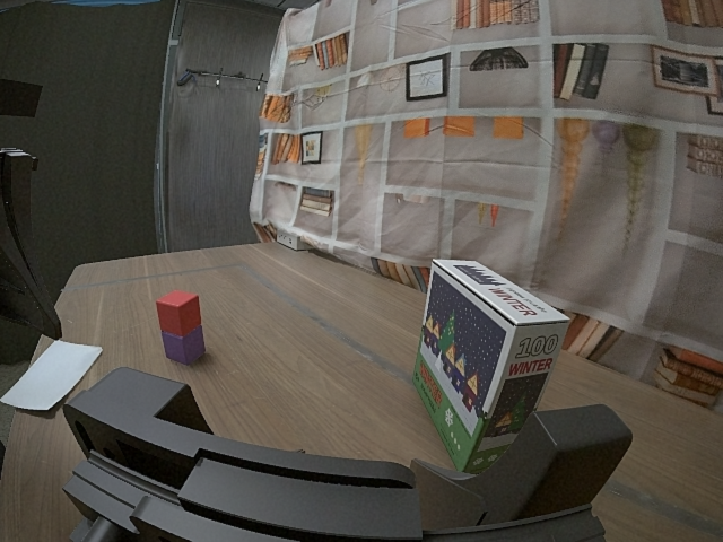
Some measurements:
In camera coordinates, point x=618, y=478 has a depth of 7.4 in.
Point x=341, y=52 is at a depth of 28.9 in.
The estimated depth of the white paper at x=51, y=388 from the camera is 8.9 in.
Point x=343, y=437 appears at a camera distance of 10.6 in.
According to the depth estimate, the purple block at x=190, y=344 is 13.5 in from the camera.
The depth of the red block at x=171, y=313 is 12.7 in.
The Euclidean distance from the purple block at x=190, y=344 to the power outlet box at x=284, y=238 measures 26.6 in.
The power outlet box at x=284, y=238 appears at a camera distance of 38.9 in.
